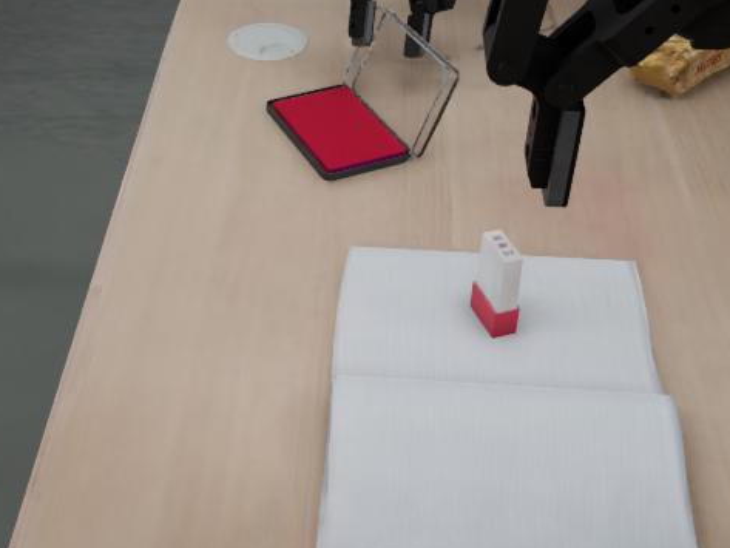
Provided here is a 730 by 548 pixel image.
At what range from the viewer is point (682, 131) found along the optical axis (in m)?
1.02

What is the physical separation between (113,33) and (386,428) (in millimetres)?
2120

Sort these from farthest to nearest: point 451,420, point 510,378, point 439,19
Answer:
1. point 439,19
2. point 510,378
3. point 451,420

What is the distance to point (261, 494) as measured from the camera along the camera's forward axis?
2.248 feet

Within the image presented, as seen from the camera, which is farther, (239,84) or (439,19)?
(439,19)

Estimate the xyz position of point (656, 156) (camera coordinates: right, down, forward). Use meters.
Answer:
(0.244, -0.098, 0.991)

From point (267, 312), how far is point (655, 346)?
26.7 cm

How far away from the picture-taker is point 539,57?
350mm

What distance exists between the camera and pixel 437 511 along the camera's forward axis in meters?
0.67

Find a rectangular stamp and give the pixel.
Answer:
(499,253)

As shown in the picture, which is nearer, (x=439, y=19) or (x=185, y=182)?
(x=185, y=182)

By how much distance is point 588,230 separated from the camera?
2.968 feet

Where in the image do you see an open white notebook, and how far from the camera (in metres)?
(466,434), 0.701 metres

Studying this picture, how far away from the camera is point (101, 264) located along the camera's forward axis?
851mm

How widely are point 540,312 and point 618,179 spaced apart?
193 millimetres

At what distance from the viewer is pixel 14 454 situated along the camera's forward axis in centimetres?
163.2

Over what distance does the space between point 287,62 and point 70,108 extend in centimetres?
138.7

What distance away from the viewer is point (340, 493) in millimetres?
676

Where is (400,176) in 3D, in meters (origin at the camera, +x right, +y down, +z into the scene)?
(0.029, -0.079, 0.955)
